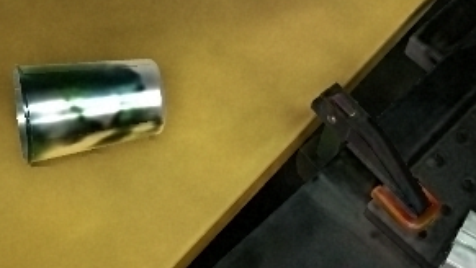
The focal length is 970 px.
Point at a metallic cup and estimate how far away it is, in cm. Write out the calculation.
Location: (95, 120)
Opposite edges: (86, 62), (95, 148)
Apparent size = sqrt((95 - 86)**2 + (148 - 62)**2) = 86 px
Actual size ~ 5.6 cm
Depth = focal length * actual size / apparent size = 970 * 5.6 / 86 = 63.2 cm
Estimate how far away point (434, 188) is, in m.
0.642
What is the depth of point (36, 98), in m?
0.608
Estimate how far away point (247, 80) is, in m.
0.708
